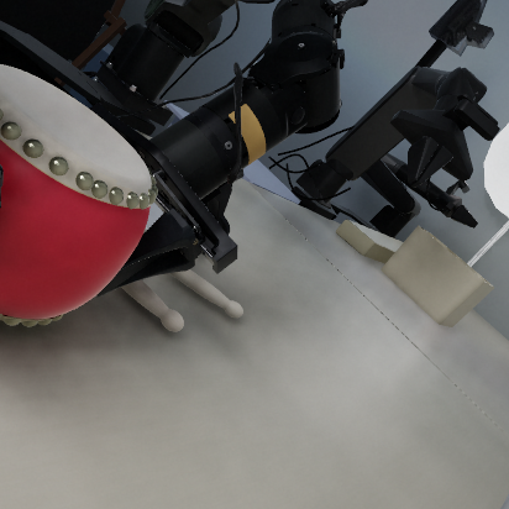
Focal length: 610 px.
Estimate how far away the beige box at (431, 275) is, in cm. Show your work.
True span ~ 23.3 cm
Edges: (399, 248), (471, 310)
Span in the image = sqrt((471 - 399)**2 + (310 - 248)**2) = 95 px
Depth = focal length * true span / span in the image = 610 * 23.3 / 95 = 149.6 cm
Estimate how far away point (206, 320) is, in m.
0.532
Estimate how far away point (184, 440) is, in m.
0.364
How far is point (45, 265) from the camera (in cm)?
30.3
